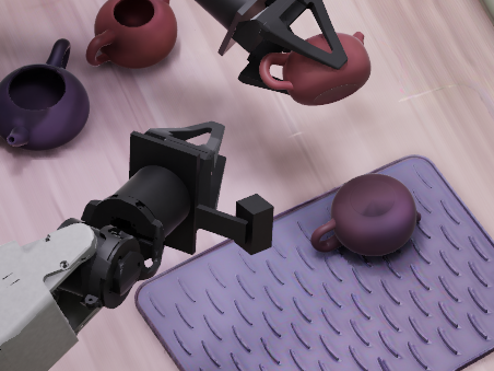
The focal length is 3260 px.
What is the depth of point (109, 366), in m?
2.997
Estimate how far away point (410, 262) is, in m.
3.065
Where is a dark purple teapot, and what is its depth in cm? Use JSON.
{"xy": [47, 91], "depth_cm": 319.1}
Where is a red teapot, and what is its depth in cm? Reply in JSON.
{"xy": [317, 82], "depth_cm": 294.1}
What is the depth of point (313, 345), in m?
3.008
